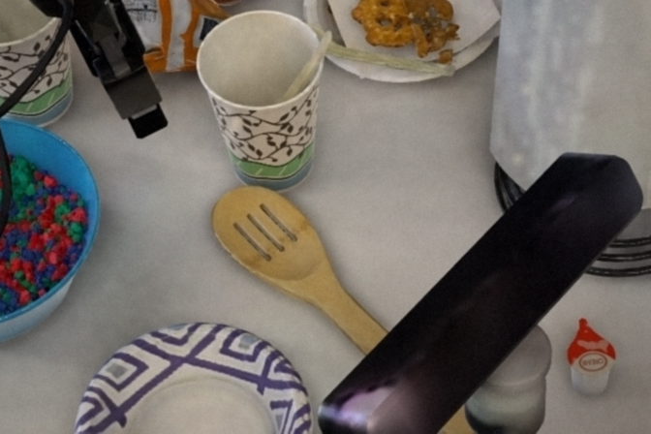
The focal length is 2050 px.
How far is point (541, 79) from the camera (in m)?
1.323
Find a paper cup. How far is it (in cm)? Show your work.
Position in the image: (246, 70)
Edges: (208, 94), (317, 106)
Size in the image = √((317 - 208)² + (106 - 94)²) = 110 px
Physical size ≈ 7.7 cm
Depth = focal length × physical size / size in the image = 2050 × 7.7 / 110 = 143.5 cm
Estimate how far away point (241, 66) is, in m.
1.459
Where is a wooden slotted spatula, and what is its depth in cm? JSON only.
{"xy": [314, 274], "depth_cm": 141.1}
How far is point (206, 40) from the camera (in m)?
1.418
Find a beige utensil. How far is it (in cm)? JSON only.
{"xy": [316, 55], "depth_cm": 139.7}
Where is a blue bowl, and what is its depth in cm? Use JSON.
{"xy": [6, 326], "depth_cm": 136.3}
